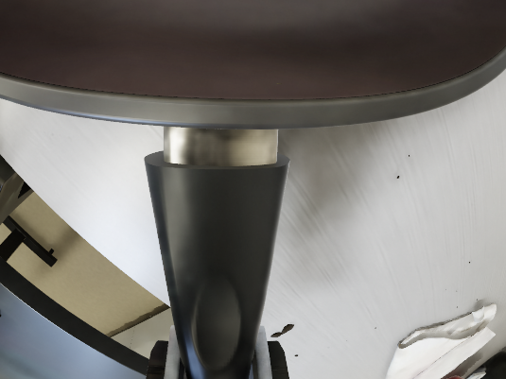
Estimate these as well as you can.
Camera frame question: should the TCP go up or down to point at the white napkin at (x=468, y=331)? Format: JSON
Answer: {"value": "down"}
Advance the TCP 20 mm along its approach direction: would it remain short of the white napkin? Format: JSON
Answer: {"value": true}
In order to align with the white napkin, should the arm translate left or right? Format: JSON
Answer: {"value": "right"}
